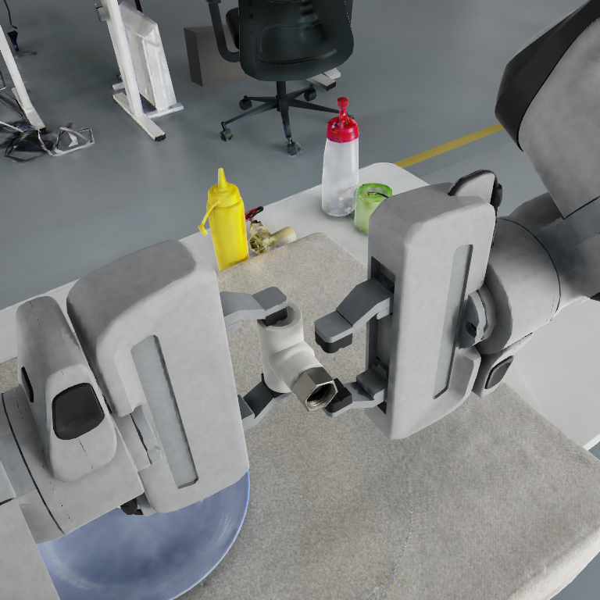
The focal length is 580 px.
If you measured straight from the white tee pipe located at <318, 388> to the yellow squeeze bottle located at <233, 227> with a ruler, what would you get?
43.8 cm
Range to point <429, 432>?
58.0 cm
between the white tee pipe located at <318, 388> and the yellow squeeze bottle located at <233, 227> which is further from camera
the yellow squeeze bottle
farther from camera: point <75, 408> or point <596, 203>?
point <596, 203>
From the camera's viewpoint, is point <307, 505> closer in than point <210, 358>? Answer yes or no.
no
